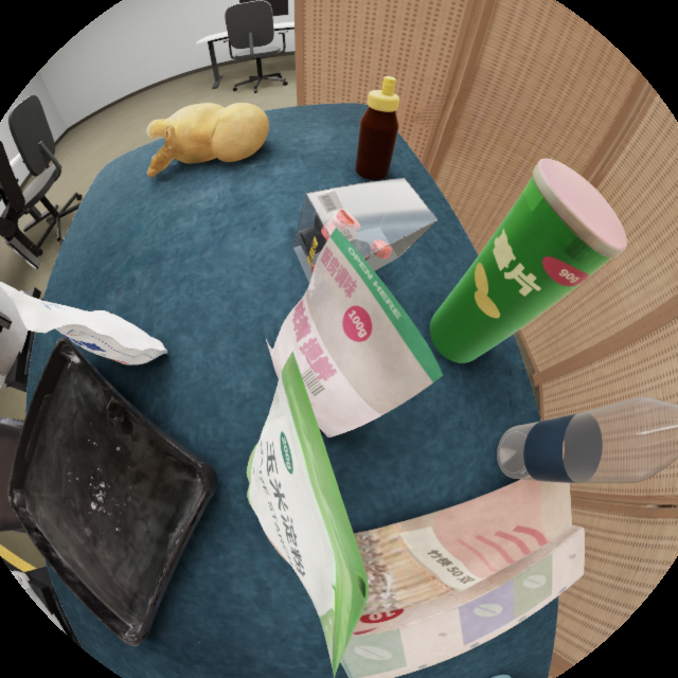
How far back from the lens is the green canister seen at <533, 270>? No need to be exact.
13 cm

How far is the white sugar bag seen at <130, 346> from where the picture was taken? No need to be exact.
20 cm

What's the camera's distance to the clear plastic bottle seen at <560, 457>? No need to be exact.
15 cm

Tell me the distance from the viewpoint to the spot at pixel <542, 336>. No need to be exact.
95 cm

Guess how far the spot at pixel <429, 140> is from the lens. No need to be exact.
64 cm

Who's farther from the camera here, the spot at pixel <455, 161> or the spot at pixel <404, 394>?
the spot at pixel <455, 161>

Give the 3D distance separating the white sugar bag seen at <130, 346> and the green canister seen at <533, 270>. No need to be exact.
31 cm

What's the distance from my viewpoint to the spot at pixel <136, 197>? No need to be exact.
36 cm

